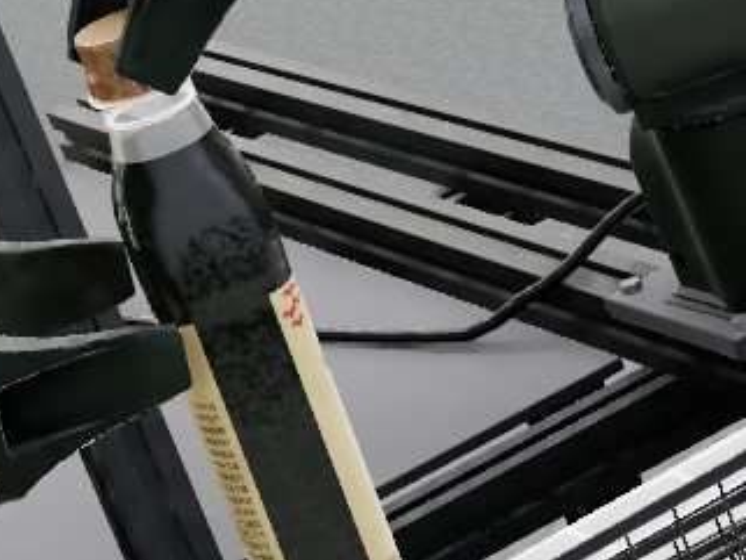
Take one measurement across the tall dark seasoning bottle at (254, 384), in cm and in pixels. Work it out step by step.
Actual size ≈ 4.8 cm
Edges: (190, 409), (325, 357)
Size in the image = √((325 − 190)² + (409 − 357)²) = 145 px
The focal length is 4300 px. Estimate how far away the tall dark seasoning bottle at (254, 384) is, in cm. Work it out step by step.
Distance = focal length × actual size ÷ size in the image = 4300 × 4.8 ÷ 145 = 142.3 cm
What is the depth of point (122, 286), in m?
1.50
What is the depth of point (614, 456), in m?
1.77
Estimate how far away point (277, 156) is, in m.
2.18
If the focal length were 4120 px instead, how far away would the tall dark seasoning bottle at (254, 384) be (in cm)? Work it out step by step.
Distance = focal length × actual size ÷ size in the image = 4120 × 4.8 ÷ 145 = 136.4 cm
